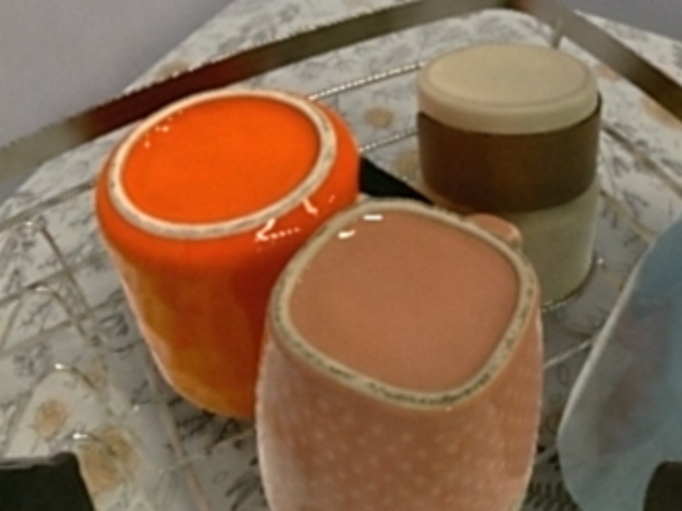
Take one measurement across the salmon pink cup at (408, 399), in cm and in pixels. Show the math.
Physical size ≈ 6.3 cm
Endpoints: (256, 399), (541, 399)
Apparent size = 541 - 256 = 285 px
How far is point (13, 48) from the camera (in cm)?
32.0
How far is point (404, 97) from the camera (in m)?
0.386
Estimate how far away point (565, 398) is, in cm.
25.9
